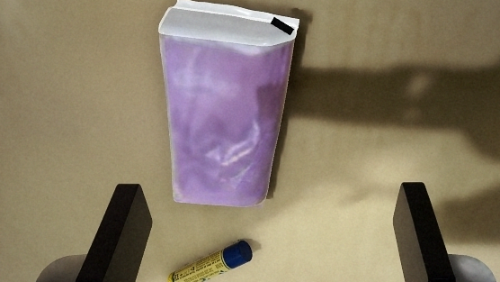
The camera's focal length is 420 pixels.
narrower than 3 centimeters, the purple packet?
No

distance from camera to the purple packet, in centimetres? Number only.
21.3

